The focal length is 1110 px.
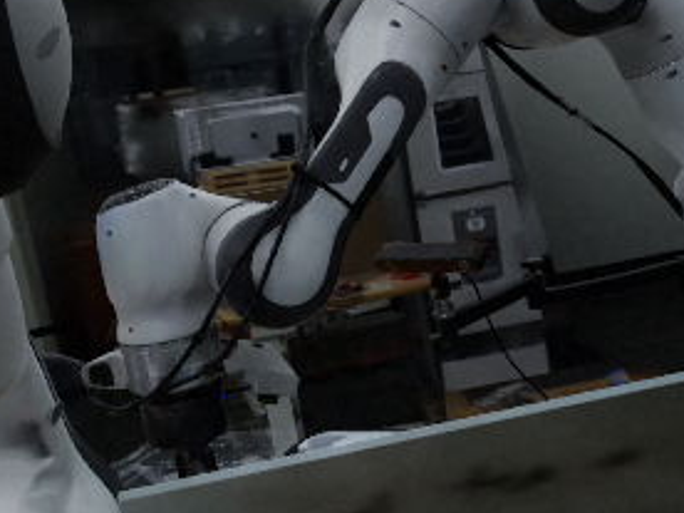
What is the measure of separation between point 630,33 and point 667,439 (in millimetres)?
558

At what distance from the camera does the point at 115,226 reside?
3.167ft

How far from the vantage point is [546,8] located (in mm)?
1010

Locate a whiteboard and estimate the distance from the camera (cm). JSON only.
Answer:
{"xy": [442, 496], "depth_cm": 64.1}

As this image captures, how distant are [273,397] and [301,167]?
219 mm

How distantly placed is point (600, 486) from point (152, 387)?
453 mm

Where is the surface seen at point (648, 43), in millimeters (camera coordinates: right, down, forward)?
(303, -211, 1082)

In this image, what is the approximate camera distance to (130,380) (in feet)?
3.286

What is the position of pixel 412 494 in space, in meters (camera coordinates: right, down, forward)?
(0.041, 0.136, 0.631)

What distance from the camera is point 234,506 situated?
604mm

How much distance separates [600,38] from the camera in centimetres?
111.2

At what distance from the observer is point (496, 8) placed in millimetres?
1079

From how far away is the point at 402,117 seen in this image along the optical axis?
969 millimetres

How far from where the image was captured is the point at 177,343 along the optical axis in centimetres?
97.8

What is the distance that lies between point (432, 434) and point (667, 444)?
159mm
